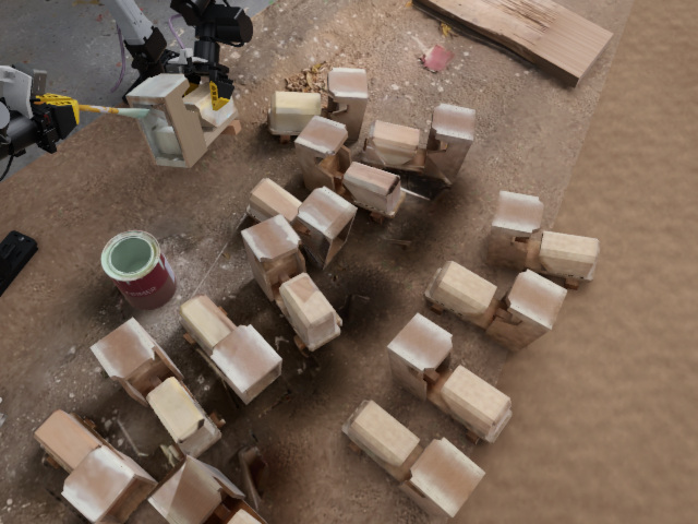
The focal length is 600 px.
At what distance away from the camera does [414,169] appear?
1.498 meters

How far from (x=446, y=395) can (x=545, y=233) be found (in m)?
0.436

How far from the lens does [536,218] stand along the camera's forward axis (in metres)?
1.251

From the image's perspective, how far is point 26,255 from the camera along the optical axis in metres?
1.332

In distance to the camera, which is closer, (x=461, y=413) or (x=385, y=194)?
(x=461, y=413)

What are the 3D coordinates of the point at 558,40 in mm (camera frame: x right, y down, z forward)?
(584, -614, 1670)

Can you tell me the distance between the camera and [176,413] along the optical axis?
1120mm

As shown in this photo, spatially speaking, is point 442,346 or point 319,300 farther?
point 319,300

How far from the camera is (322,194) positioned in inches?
50.25

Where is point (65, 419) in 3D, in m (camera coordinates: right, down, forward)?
(-0.530, 0.295, 1.123)

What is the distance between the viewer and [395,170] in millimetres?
1506

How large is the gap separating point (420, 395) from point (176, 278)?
0.607 meters

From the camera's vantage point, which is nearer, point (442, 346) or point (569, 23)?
point (442, 346)

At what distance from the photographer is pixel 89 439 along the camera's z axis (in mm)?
1113

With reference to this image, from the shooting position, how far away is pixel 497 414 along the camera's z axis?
1.122m

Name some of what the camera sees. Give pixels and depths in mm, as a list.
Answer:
- unpainted wooden toy vehicle (171, 401): 1134 mm
- paintbrush (142, 112): 1179 mm

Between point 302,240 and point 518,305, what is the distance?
478 mm

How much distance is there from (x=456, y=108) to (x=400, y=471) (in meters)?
0.814
